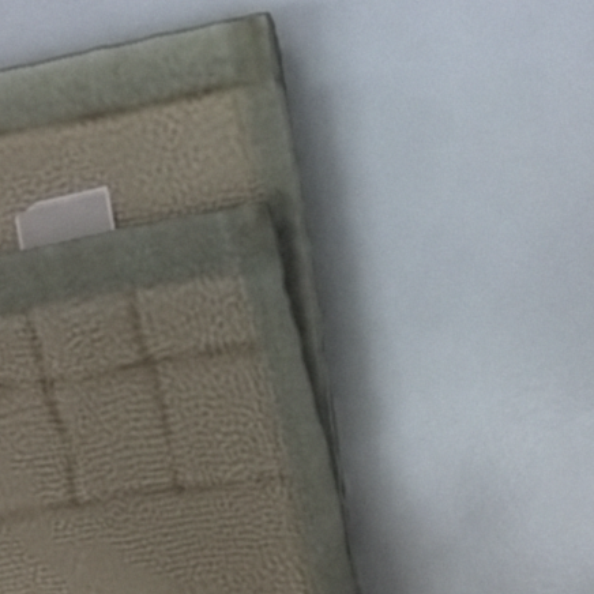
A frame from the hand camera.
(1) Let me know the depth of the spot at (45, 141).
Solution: 17.1 cm.
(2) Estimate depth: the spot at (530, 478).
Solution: 16.8 cm.
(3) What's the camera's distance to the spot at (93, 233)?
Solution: 16.9 cm.
